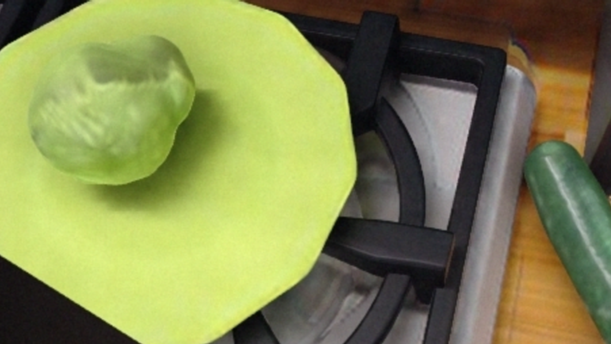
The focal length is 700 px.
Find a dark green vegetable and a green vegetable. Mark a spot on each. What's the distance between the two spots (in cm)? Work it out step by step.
Dark green vegetable: pixel (608, 251), depth ~ 17.1 cm
Green vegetable: pixel (125, 92), depth ~ 14.0 cm
Offset across the image ~ 11.2 cm
Depth offset = 17.1 - 14.0 = 3.1 cm
Distance = sqrt(offset across the image**2 + depth offset**2) = sqrt(11.2**2 + 3.1**2) = 11.6 cm
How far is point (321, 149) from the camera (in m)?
0.160
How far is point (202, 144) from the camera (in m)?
0.167
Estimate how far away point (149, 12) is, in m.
0.176
